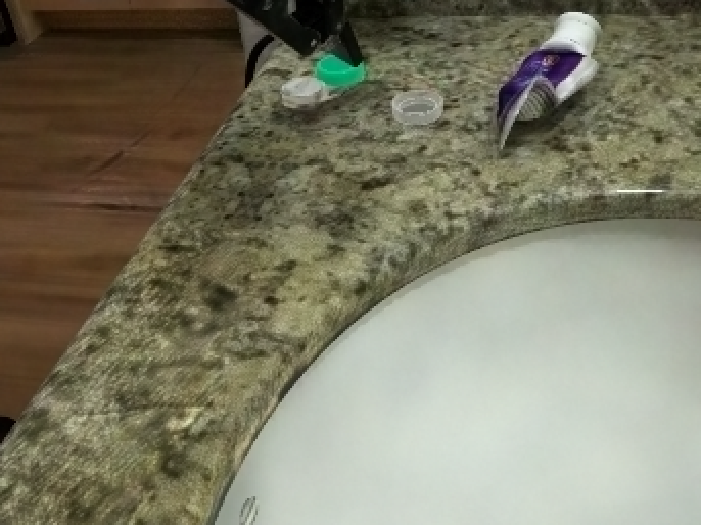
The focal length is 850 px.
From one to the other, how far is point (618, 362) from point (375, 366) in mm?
140

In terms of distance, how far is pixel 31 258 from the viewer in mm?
1946

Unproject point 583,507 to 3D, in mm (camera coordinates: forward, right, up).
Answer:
(441, 119, -125)

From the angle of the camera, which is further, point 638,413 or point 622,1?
point 622,1

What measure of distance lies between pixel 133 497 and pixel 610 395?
0.266 meters

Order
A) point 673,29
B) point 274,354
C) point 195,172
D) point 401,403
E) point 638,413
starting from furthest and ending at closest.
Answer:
point 673,29 > point 195,172 > point 638,413 > point 401,403 > point 274,354

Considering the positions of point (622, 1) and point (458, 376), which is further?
point (622, 1)

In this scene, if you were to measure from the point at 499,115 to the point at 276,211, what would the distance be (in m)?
0.143

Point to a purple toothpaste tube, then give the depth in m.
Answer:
[567, 64], 0.510 m

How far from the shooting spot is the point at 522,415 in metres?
0.455

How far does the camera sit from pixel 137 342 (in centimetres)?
38.2

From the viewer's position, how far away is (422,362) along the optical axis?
0.438m

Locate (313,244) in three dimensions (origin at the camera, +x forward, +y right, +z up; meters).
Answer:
(0.428, -0.019, 0.009)

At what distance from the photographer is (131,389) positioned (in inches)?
14.14

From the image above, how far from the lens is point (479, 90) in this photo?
1.773 feet

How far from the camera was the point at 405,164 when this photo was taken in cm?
47.9

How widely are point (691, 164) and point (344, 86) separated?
21.4cm

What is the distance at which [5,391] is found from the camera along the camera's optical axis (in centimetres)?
160.8
